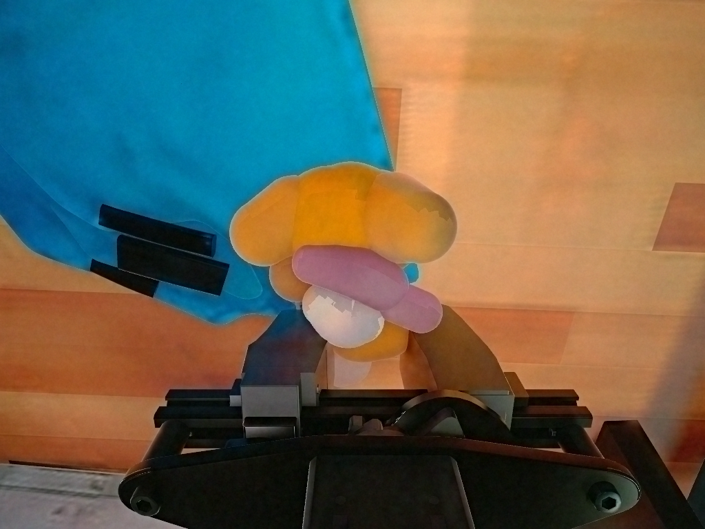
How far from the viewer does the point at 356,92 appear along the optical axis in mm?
162

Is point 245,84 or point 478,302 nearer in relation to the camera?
point 245,84

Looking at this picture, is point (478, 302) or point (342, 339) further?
point (478, 302)

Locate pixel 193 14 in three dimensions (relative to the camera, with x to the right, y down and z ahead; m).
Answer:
(-0.050, -0.079, 0.152)

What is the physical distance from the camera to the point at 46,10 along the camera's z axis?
0.152 meters

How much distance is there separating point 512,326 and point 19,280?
0.216 meters

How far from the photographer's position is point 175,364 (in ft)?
0.749

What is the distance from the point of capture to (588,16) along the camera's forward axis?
0.160 m

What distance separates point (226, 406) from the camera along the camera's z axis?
0.382ft

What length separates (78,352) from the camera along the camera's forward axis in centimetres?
22.6

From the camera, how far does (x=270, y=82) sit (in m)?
0.161

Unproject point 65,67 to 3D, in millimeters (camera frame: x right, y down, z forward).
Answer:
(-95, -65, 160)

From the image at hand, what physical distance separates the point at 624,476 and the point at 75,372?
0.759 ft

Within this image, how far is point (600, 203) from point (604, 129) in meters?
0.029

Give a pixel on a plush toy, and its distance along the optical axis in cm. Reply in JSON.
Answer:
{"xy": [379, 221], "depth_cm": 11.0}

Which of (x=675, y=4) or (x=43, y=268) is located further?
(x=43, y=268)

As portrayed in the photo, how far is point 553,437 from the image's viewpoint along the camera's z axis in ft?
0.364

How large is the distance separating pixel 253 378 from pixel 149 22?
0.120 m
